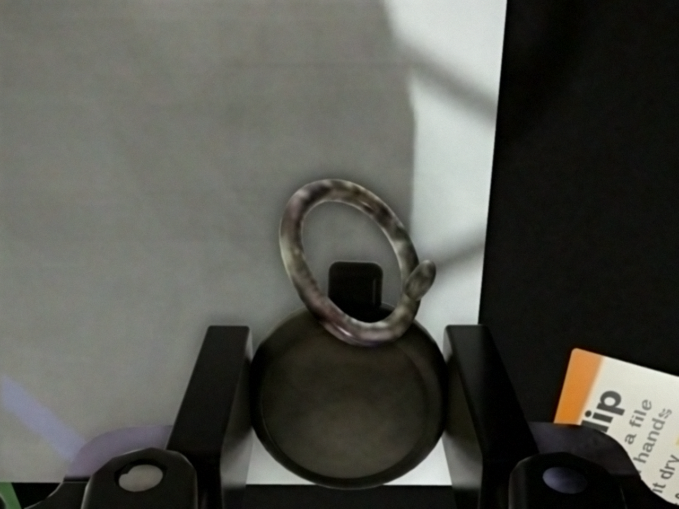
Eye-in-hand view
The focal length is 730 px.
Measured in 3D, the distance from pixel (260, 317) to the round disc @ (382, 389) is 3.9 centimeters.
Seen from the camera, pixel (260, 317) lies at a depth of 14.5 centimeters.
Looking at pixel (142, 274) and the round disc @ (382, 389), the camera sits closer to the round disc @ (382, 389).
